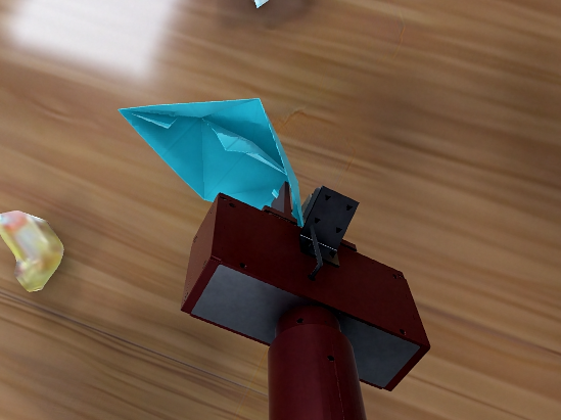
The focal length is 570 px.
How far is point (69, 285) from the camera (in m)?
0.556
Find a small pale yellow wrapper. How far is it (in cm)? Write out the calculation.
Pixel: (43, 258)
Edges: (20, 211), (46, 282)
Apparent span = sqrt((46 - 20)**2 + (282 - 211)**2) = 76 px
Real span ~ 7.1 cm
Depth = focal length * real span / apparent span = 570 * 7.1 / 76 = 53.2 cm
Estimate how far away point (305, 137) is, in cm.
58.1
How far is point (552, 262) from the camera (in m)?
0.529
